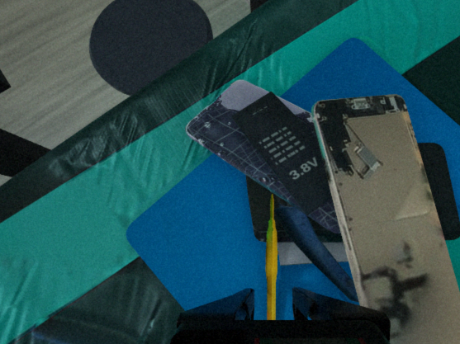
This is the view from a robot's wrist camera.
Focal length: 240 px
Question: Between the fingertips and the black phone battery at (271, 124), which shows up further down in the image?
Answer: The fingertips are further down in the image.

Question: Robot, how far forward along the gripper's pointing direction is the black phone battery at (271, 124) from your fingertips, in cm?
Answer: Roughly 3.8 centimetres ahead of the tips.

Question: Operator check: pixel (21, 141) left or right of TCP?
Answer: Pixel (21, 141)? left.

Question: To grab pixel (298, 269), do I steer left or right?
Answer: Right!

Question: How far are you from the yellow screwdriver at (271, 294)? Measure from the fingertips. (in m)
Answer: 0.019 metres away.

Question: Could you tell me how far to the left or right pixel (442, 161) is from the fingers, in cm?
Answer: About 12.6 centimetres to the right, I think.

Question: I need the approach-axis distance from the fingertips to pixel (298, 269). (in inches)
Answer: Roughly 1.5 inches.

